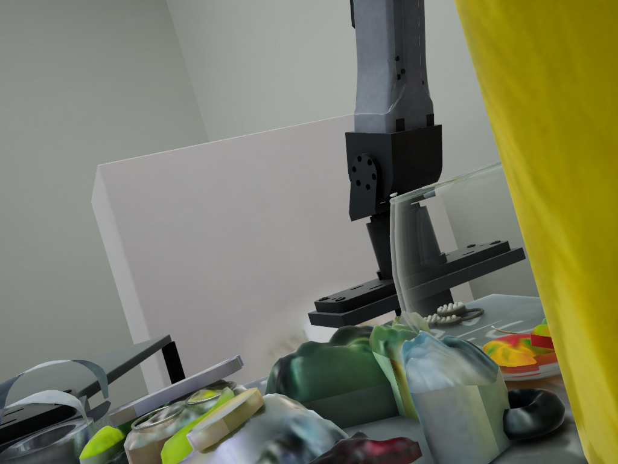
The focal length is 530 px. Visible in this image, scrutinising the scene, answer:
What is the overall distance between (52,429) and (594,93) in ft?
0.848

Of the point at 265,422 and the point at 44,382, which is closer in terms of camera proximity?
the point at 265,422

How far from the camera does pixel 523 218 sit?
0.117m

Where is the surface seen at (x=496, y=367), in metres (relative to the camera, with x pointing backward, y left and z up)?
(-0.160, -0.057, -0.041)

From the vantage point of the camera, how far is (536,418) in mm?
143

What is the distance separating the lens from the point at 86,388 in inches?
21.33

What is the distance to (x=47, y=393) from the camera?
227mm

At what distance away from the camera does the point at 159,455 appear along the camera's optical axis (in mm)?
189

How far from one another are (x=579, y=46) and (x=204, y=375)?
0.585 feet

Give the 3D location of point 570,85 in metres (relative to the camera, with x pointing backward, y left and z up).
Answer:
(-0.092, -0.046, 0.026)

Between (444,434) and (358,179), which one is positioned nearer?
(444,434)

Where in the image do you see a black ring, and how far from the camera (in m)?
(526, 411), 0.145 m

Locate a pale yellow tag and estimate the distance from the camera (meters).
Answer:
(250, 402), 0.170 meters

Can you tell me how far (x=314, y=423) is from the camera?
164 mm

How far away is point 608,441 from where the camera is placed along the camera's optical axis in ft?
0.351

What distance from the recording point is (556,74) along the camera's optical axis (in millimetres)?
94

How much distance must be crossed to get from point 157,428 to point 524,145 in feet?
0.524

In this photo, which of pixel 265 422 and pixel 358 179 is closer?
pixel 265 422

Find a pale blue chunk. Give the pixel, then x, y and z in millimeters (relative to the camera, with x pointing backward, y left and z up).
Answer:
[475,402], at (-142, -45, -46)

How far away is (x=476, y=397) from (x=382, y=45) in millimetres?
373
